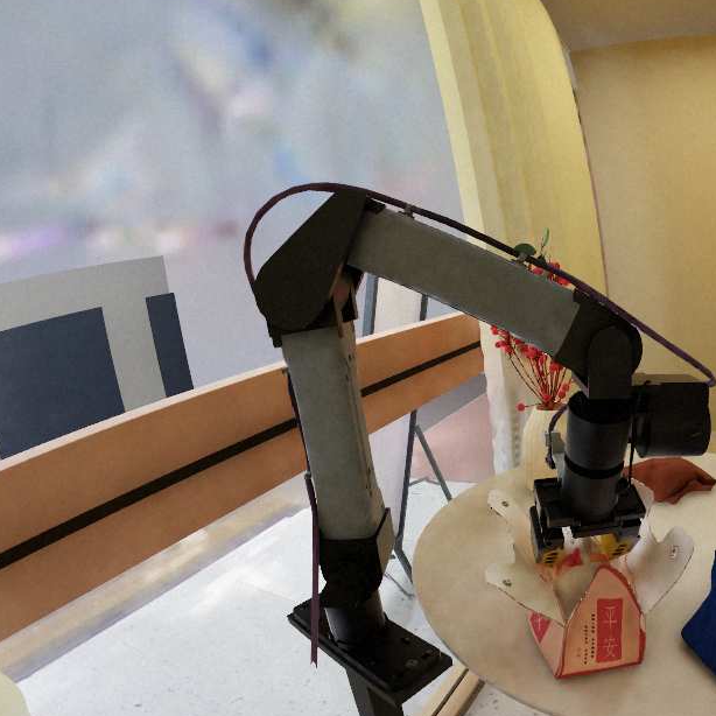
how far away is the surface at x=393, y=408 from the camera in this shot It's about 853 mm away.
Can you tell how far the surface at x=637, y=638 is from the camera? The depth is 351 mm.
What's the distance to the surface at x=651, y=669 from the camera position? It's roughly 335 mm from the lens.
At what distance from the camera does the surface at x=261, y=415 appear? The camera is 618 mm from the surface at x=261, y=415.
Estimate how far from the lens the surface at x=402, y=282 is. The camera is 381 mm from the surface at x=402, y=282.
